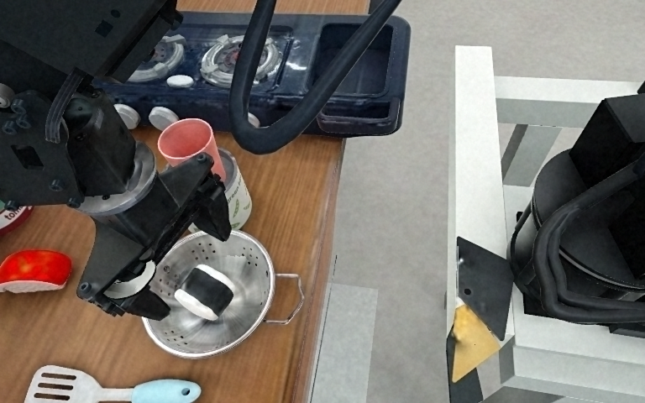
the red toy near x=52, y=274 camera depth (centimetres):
33
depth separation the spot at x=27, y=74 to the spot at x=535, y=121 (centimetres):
38
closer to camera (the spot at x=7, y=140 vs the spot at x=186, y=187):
spot at x=7, y=140
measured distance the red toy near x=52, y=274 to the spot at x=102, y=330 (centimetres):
6
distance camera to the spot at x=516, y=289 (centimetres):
30
